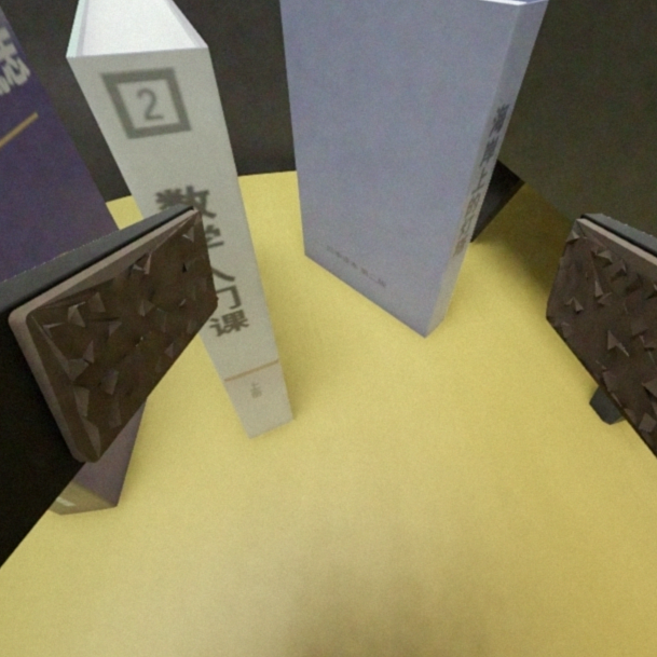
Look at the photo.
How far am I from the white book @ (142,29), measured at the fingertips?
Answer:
12.5 cm
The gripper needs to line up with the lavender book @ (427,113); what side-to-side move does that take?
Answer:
right 3.0 cm
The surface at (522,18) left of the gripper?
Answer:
nope
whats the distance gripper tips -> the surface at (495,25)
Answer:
15.9 cm
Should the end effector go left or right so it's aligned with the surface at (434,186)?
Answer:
right
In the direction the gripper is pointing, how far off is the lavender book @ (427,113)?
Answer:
16.7 cm
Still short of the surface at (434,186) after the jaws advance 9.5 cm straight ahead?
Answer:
yep
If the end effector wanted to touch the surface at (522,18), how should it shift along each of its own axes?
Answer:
right 6.5 cm; up 6.9 cm; forward 13.3 cm
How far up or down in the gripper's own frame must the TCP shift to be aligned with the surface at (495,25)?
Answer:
up 6.7 cm
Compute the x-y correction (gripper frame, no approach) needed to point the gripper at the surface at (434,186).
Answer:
right 3.9 cm; down 1.5 cm
